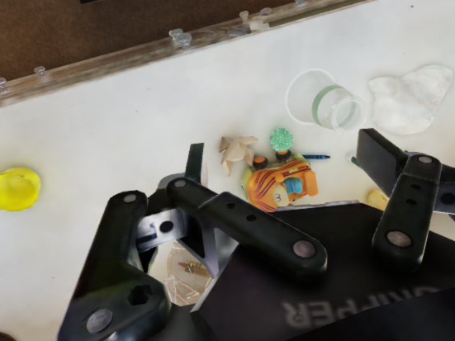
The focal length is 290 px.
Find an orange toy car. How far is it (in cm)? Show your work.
Position in the image: (272, 191)
Edge pixels: (243, 192), (310, 167)
Size in pixels = √((310 - 243)² + (192 - 167)²) = 72 px
Physical size ≈ 11.9 cm
Depth = focal length · physical size / size in pixels = 290 · 11.9 / 72 = 47.9 cm
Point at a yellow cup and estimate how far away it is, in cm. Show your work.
Position in the image: (7, 191)
Edge pixels: (12, 167), (12, 212)
Size in pixels = 212 - 167 = 45 px
Physical size ≈ 6.1 cm
Depth = focal length · physical size / size in pixels = 290 · 6.1 / 45 = 39.3 cm
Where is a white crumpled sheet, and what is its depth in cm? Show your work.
Position in the image: (410, 96)
Edge pixels: (407, 73), (421, 131)
Size in pixels = √((421 - 407)² + (131 - 73)²) = 60 px
Physical size ≈ 10.6 cm
Depth = focal length · physical size / size in pixels = 290 · 10.6 / 60 = 51.2 cm
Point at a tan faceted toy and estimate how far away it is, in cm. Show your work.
Position in the image: (227, 163)
Edge pixels: (223, 169), (248, 135)
Size in pixels = √((248 - 223)² + (169 - 135)²) = 42 px
Physical size ≈ 6.5 cm
Depth = focal length · physical size / size in pixels = 290 · 6.5 / 42 = 44.9 cm
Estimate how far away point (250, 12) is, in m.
1.248
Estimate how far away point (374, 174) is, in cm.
14.8
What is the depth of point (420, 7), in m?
0.486
